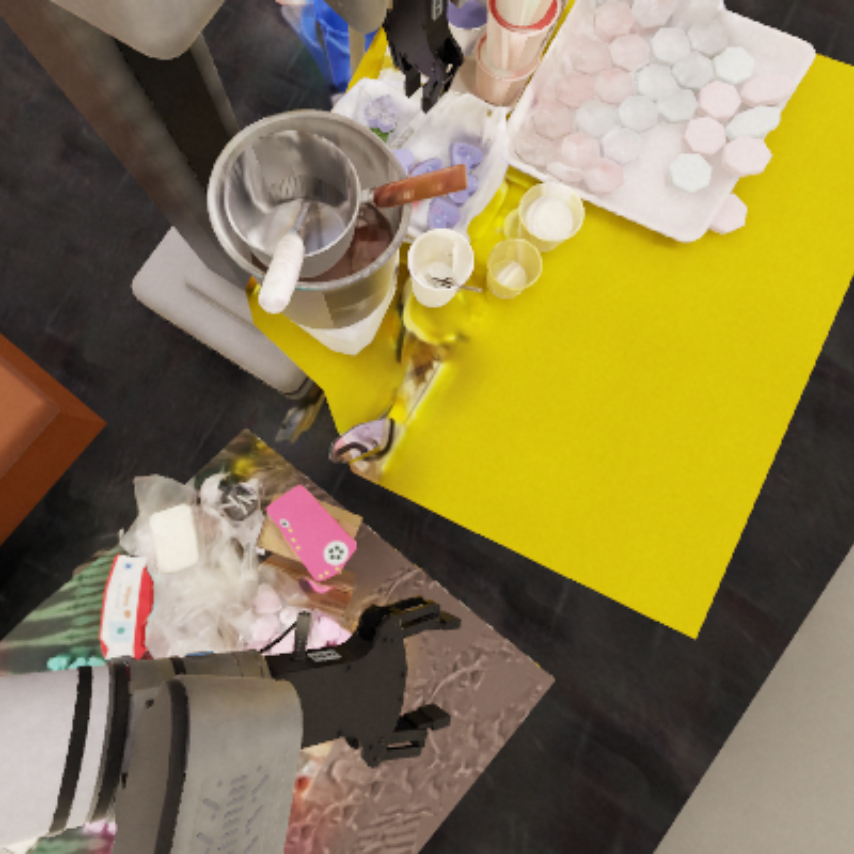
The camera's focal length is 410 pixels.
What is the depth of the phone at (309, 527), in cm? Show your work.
True span ~ 15.6 cm
Edge pixels: (284, 493), (341, 569)
Span in pixels = sqrt((341 - 284)**2 + (569 - 493)**2) = 95 px
Depth = focal length * true span / span in pixels = 410 * 15.6 / 95 = 67.3 cm
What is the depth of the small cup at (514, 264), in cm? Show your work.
True span ~ 6.1 cm
Edge pixels: (514, 239), (514, 296)
Span in pixels = 296 - 239 = 57 px
Depth = focal length * true span / span in pixels = 410 * 6.1 / 57 = 43.9 cm
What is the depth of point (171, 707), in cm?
11.6
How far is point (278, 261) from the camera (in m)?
0.295
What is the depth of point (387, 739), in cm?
26.0
